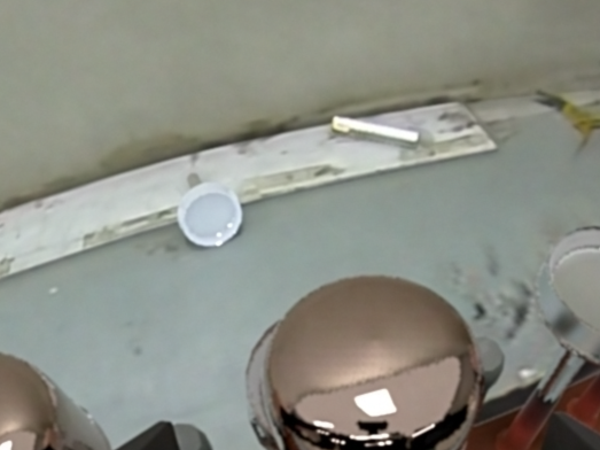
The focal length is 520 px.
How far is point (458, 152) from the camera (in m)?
0.508
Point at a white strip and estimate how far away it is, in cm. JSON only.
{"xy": [246, 173], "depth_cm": 48.8}
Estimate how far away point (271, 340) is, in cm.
11.8
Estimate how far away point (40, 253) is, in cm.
42.0
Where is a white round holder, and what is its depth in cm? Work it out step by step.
Pixel: (203, 217)
Endpoints: (200, 244), (218, 183)
Span in pixels = sqrt((218 - 200)^2 + (244 - 183)^2) = 64 px
True span: about 5.4 cm
Depth = focal length * true span / span in pixels = 520 * 5.4 / 64 = 43.9 cm
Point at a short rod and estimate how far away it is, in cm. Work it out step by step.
Pixel: (356, 130)
Endpoints: (332, 124), (419, 139)
Span in pixels = sqrt((419 - 332)^2 + (139 - 124)^2) = 88 px
True span: about 9.1 cm
Depth = focal length * true span / span in pixels = 520 * 9.1 / 88 = 53.8 cm
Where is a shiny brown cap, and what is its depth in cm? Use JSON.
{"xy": [386, 390], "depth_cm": 10.2}
